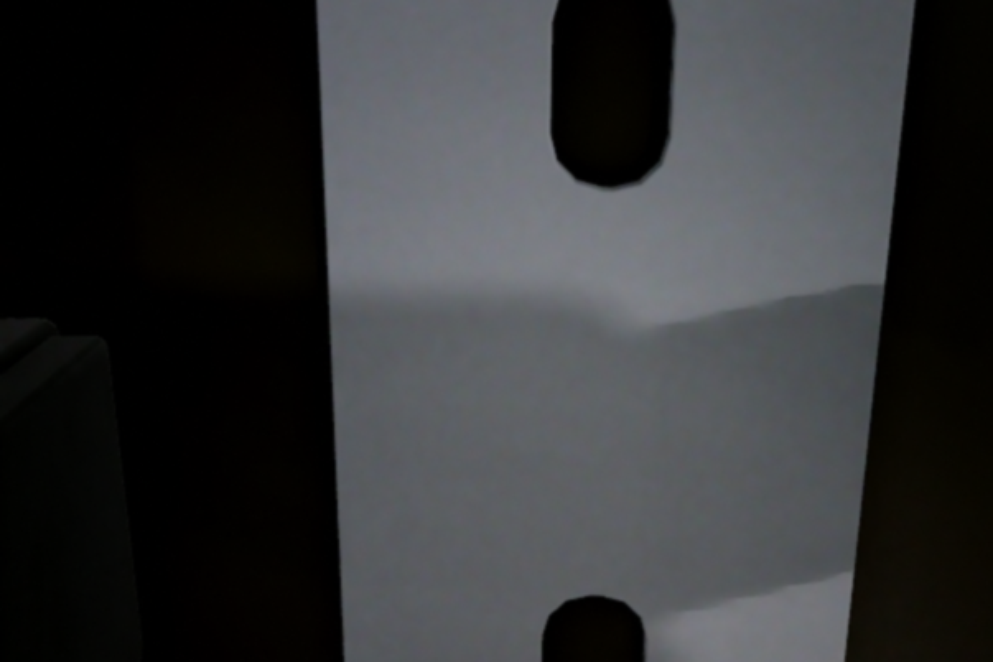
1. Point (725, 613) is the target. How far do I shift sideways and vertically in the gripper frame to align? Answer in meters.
0.012 meters to the right; 0.020 meters down
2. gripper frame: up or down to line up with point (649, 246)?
up
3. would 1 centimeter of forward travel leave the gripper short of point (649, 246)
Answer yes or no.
yes
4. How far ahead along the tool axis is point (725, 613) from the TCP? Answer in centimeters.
2.1 centimeters
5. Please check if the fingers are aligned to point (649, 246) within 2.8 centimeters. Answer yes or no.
yes
